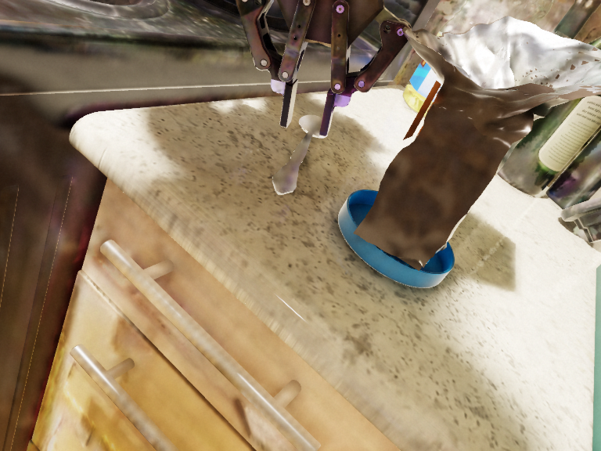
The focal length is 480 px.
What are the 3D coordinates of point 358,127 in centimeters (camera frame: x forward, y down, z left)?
(55.1, -11.4, -6.7)

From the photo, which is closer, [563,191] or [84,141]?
[84,141]

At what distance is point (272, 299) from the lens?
275mm

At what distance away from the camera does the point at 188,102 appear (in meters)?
0.413

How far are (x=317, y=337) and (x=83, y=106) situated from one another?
22.2cm

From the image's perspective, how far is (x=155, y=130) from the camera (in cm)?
34.9

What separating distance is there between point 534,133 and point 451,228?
1.311 ft

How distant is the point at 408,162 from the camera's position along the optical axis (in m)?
0.296

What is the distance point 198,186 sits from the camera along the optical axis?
0.319 m

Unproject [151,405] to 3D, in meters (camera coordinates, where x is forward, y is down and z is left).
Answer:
(0.422, 0.158, 0.130)

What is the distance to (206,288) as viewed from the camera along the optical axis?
1.131 feet

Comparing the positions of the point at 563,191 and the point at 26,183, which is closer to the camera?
the point at 26,183

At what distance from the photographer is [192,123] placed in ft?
1.253

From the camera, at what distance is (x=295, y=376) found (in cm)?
32.1

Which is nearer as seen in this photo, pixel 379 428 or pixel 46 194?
pixel 379 428

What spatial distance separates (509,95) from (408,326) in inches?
6.14

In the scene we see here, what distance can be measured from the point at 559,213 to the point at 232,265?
54.3cm
